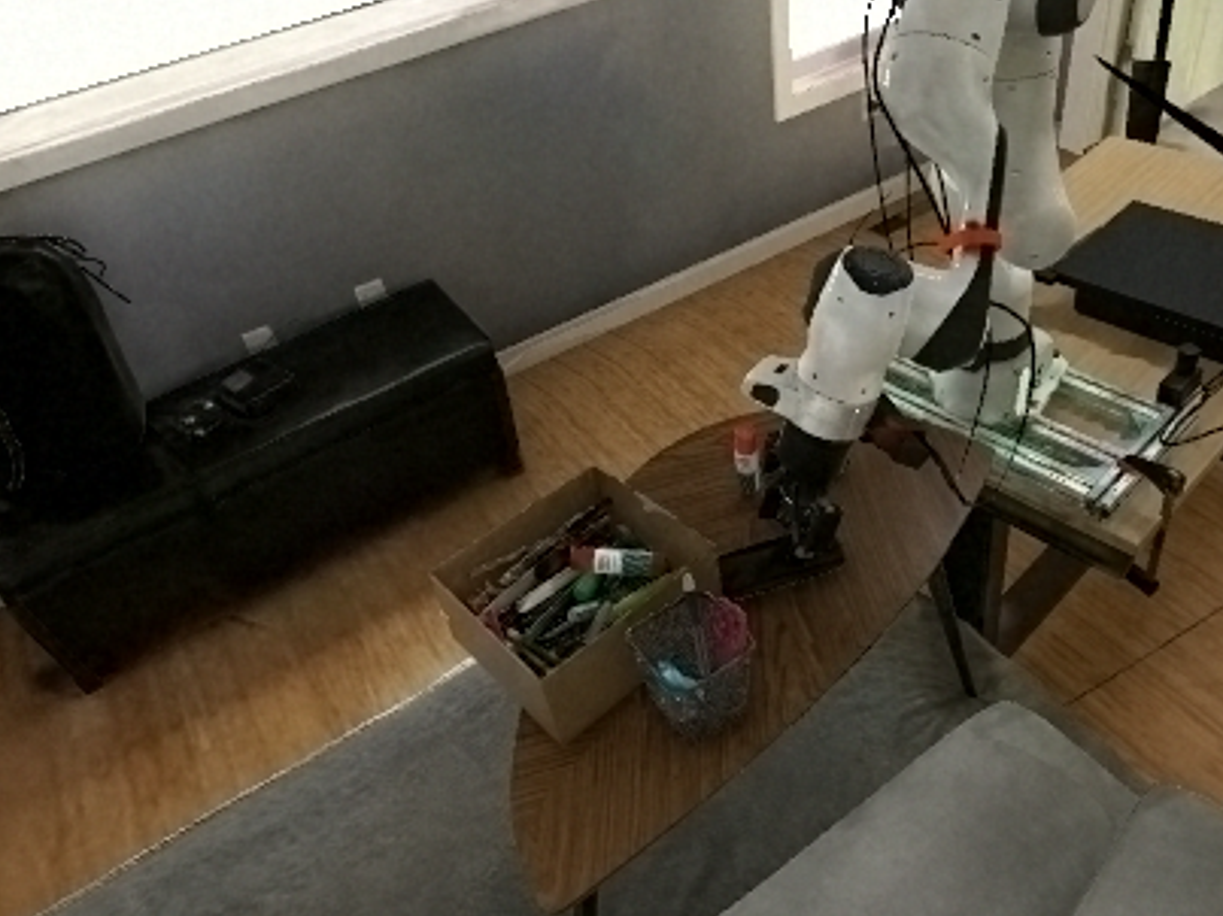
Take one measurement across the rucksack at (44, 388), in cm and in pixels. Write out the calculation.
True span ≈ 54.7 cm
Opposite edges: (8, 237), (66, 479)
Span in pixels = √((66 - 8)² + (479 - 237)²) = 249 px
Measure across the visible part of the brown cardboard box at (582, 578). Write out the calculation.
True span ≈ 25.3 cm
Opposite edges: (488, 673), (658, 503)
Span in pixels = √((658 - 488)² + (673 - 503)²) = 240 px
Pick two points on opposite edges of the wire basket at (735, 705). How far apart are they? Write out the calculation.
True span ≈ 13.8 cm
Opposite edges: (662, 607), (736, 721)
Span in pixels = √((736 - 662)² + (721 - 607)²) = 136 px
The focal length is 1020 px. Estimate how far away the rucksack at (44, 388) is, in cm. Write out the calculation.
Depth = focal length · true span / span in pixels = 1020 · 54.7 / 249 = 224.1 cm
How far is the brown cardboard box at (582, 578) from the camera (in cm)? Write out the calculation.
Depth = focal length · true span / span in pixels = 1020 · 25.3 / 240 = 107.5 cm
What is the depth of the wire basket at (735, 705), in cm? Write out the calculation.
Depth = focal length · true span / span in pixels = 1020 · 13.8 / 136 = 103.5 cm
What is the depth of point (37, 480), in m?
2.244
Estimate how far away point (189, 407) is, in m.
2.419
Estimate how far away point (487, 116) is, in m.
2.703
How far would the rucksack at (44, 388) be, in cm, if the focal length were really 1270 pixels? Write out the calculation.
Depth = focal length · true span / span in pixels = 1270 · 54.7 / 249 = 279.0 cm
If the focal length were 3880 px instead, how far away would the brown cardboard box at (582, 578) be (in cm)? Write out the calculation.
Depth = focal length · true span / span in pixels = 3880 · 25.3 / 240 = 409.0 cm
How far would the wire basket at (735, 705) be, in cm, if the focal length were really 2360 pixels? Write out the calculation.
Depth = focal length · true span / span in pixels = 2360 · 13.8 / 136 = 239.5 cm
